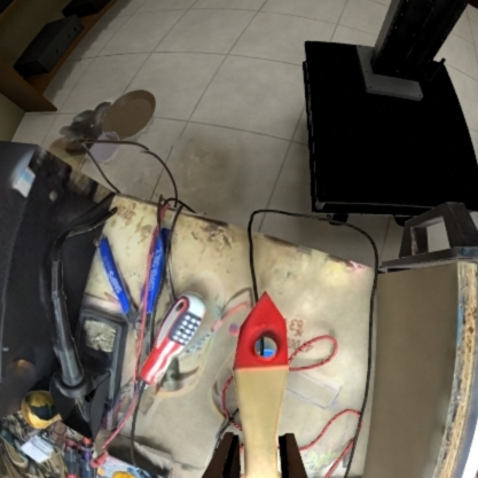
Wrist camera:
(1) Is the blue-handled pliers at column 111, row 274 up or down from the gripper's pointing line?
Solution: The gripper should go up.
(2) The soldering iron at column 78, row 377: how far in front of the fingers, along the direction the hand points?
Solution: 90 millimeters.
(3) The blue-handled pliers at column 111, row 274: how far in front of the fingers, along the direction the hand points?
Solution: 137 millimeters.
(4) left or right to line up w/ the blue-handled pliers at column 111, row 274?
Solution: For the blue-handled pliers at column 111, row 274, it's left.
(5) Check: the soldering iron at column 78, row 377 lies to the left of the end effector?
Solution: yes
